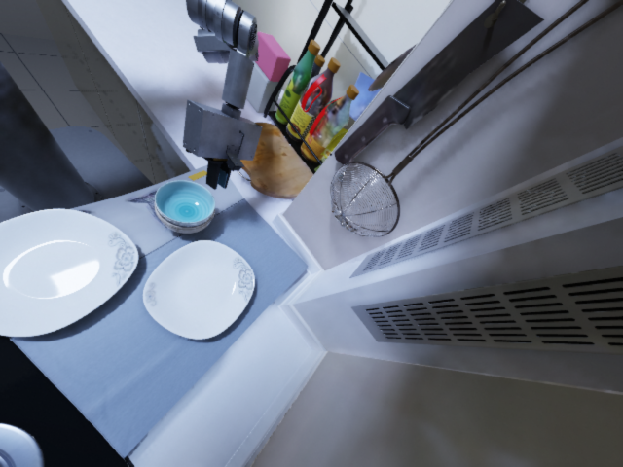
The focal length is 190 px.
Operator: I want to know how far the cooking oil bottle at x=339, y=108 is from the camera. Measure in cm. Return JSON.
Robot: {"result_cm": 64.4}
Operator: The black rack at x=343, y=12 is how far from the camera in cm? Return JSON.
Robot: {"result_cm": 60.8}
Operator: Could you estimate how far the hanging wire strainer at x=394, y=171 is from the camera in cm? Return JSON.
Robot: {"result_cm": 29.0}
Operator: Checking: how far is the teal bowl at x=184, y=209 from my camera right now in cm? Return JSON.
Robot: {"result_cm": 48.6}
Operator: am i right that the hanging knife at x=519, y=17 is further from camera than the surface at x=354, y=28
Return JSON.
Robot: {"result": false}
